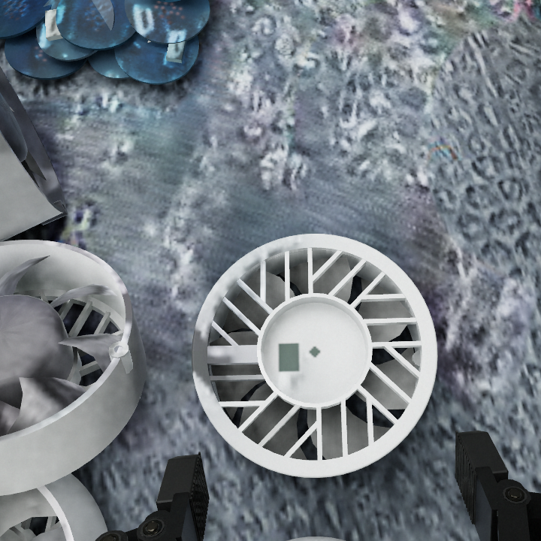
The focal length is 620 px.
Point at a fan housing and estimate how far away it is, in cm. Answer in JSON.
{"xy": [322, 342], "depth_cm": 19.6}
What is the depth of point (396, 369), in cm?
20.8
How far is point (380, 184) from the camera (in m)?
0.236
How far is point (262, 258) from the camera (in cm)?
19.9
